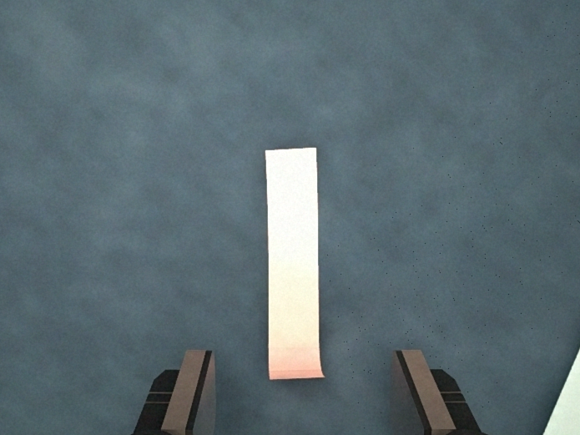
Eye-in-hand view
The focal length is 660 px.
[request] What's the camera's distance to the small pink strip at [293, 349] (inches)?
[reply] 7.7 inches
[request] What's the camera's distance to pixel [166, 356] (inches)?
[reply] 7.9 inches
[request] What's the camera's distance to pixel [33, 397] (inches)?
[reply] 7.9 inches
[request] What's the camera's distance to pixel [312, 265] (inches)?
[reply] 7.8 inches
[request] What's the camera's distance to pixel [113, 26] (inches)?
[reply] 7.6 inches
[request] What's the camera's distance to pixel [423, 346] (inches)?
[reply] 7.9 inches
